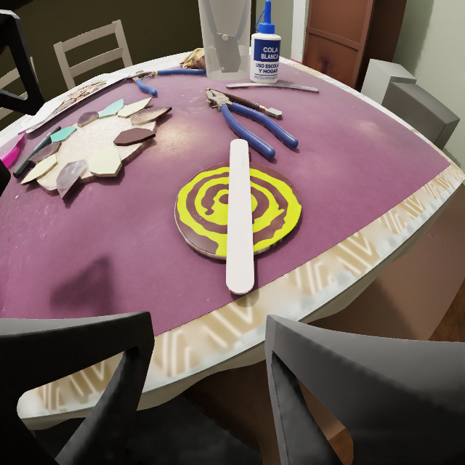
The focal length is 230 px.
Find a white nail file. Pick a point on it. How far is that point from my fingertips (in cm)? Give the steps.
Where the fingertips would meet: pixel (207, 330), depth ≈ 7.6 cm
White nail file: pixel (235, 260), depth ≈ 16.4 cm
Forward = object depth - fingertip depth = 16.4 - 7.6 = 8.8 cm
Right of the fingertips ≈ 1.1 cm
Down from the fingertips ≈ -1.5 cm
Distance = sqrt(forward^2 + right^2 + down^2) = sqrt(8.8^2 + 1.1^2 + (-1.5)^2) = 9.0 cm
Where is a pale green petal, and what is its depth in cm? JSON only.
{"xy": [102, 162], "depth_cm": 23.4}
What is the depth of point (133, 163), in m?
0.249
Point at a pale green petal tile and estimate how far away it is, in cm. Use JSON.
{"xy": [33, 174], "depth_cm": 23.8}
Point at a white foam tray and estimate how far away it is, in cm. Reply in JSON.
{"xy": [116, 78], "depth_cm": 46.7}
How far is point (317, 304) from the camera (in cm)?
15.8
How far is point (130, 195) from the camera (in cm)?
22.0
